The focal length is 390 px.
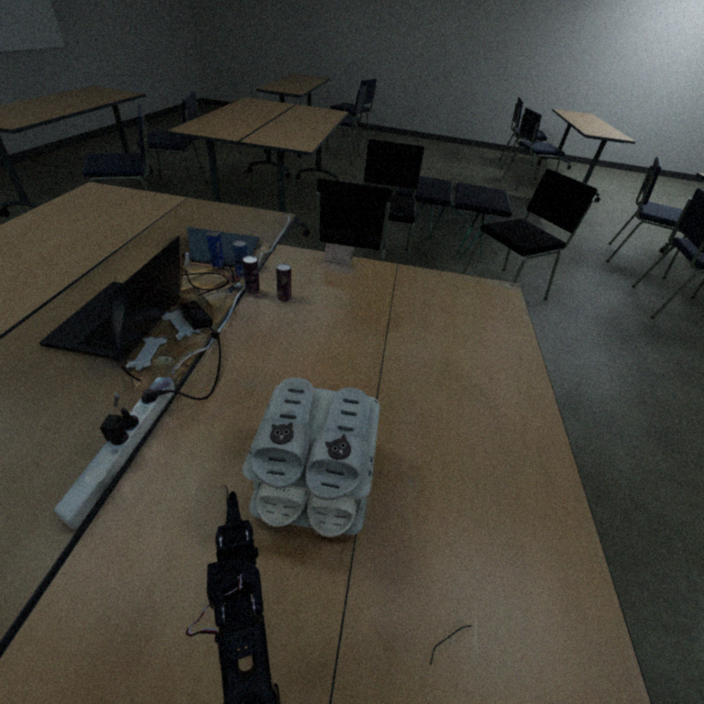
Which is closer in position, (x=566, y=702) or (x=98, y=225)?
(x=566, y=702)

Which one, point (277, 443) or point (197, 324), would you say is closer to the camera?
point (277, 443)

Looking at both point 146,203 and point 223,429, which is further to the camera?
point 146,203

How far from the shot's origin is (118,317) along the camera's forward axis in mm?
1055

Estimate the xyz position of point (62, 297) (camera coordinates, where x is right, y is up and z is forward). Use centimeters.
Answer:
(-98.5, 18.6, 134.5)

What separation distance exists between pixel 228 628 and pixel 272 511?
1.259 feet

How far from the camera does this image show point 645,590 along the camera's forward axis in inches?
59.14

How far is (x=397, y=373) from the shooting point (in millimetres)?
1226

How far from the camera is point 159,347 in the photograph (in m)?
1.201

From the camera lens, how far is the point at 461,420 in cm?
110.8

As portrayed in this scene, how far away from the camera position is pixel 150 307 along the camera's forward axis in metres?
1.218

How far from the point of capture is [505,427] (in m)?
1.103

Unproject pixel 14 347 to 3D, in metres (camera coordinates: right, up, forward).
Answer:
(-0.982, 0.012, 1.148)

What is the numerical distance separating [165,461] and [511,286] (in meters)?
1.465

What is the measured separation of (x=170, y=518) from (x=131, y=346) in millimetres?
577

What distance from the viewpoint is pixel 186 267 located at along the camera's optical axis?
1.550 meters

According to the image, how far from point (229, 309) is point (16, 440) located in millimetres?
681
